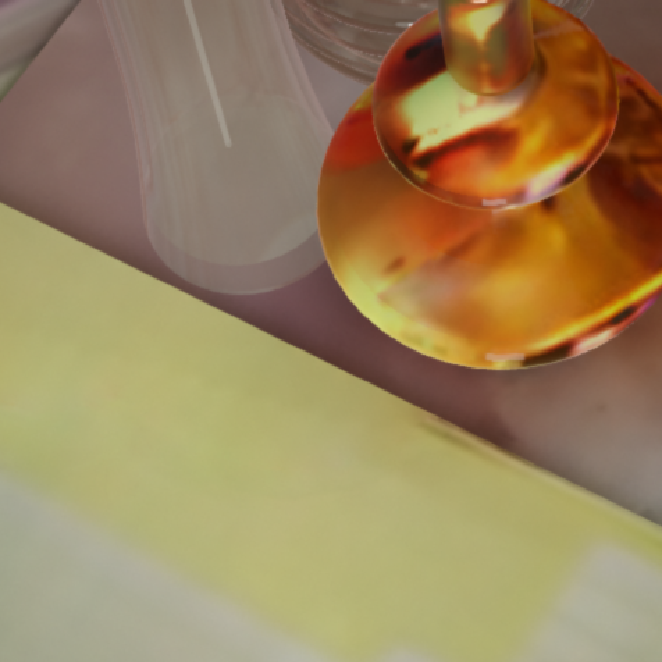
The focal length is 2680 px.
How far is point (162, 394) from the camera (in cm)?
60.1
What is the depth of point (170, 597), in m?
0.579
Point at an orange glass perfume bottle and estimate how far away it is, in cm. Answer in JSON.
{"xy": [498, 232], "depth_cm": 54.5}
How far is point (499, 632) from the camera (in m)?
0.568
